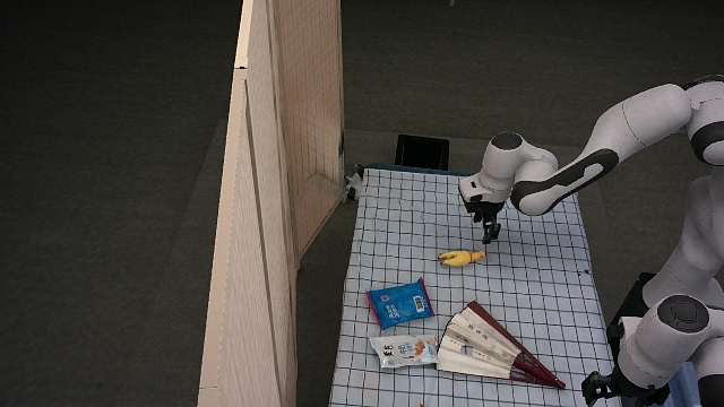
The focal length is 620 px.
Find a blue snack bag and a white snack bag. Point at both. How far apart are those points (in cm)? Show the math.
Blue snack bag: at (414, 306), depth ≈ 166.9 cm
White snack bag: at (427, 352), depth ≈ 157.0 cm
Offset across the image ≈ 10.0 cm
Depth offset = 166.9 - 157.0 = 9.9 cm
Distance = sqrt(offset across the image^2 + depth offset^2) = sqrt(10.0^2 + 9.9^2) = 14.1 cm
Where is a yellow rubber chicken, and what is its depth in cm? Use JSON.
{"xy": [462, 259], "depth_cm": 179.1}
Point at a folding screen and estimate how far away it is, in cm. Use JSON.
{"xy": [272, 102], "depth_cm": 135.5}
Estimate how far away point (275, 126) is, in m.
1.451
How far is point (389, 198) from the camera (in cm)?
198.5
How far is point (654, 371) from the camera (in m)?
1.019
